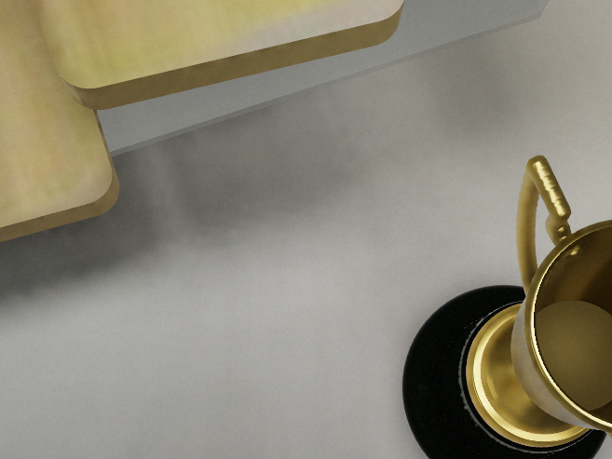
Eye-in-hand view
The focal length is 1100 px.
**What's the distance from my viewpoint to the gold trophy located at x=509, y=384 (inches)?**
Approx. 8.3 inches

**Has the spot at pixel x=160, y=9 got more than 14 inches of space between it and the camera?**
No

**From the camera, how far is the spot at pixel x=268, y=200 (inches)?**
Approx. 10.2 inches

